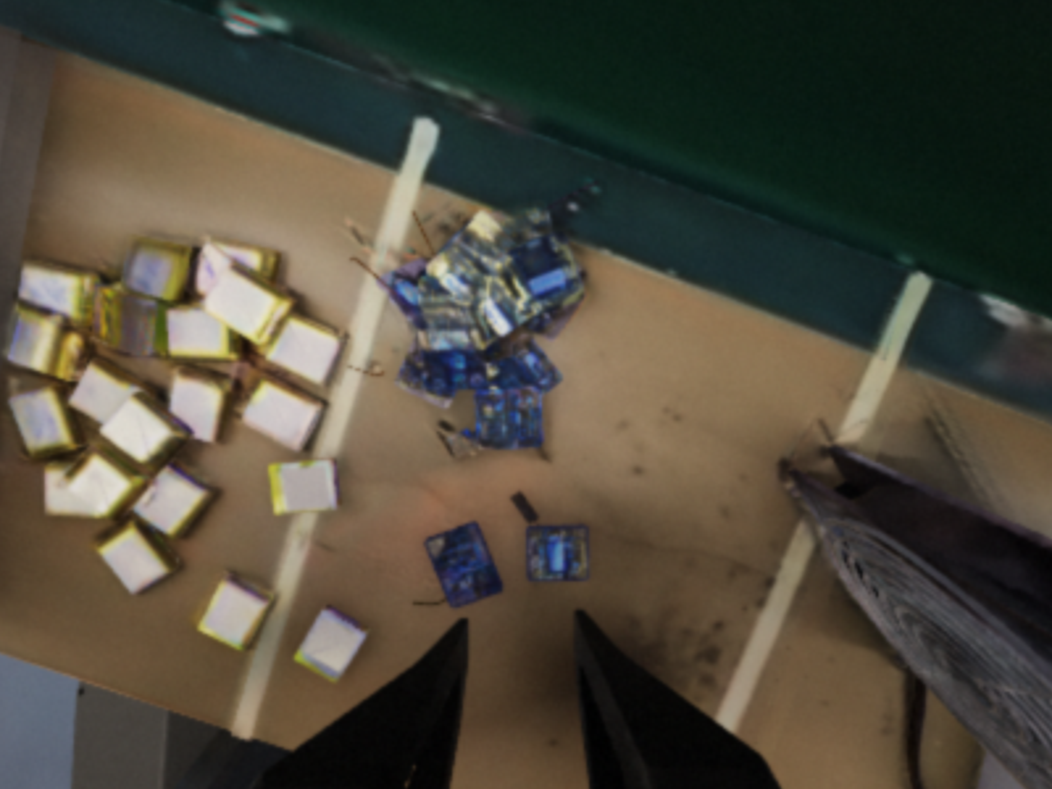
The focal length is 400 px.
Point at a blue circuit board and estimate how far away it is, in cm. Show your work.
Location: (569, 545)
Edges: (526, 536), (588, 536)
Size in the image = 588 - 526 = 62 px
Real size ~ 3.2 cm
Distance from the camera = focal length * real size / size in the image = 400 * 3.2 / 62 = 20.6 cm
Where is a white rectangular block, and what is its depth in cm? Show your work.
Location: (248, 611)
Edges: (221, 641), (249, 584)
Size in the image = sqrt((249 - 221)**2 + (641 - 584)**2) = 64 px
Real size ~ 3.3 cm
Distance from the camera = focal length * real size / size in the image = 400 * 3.3 / 64 = 20.6 cm
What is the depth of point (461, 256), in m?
0.175
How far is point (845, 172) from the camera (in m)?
0.197
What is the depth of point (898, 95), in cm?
19.4
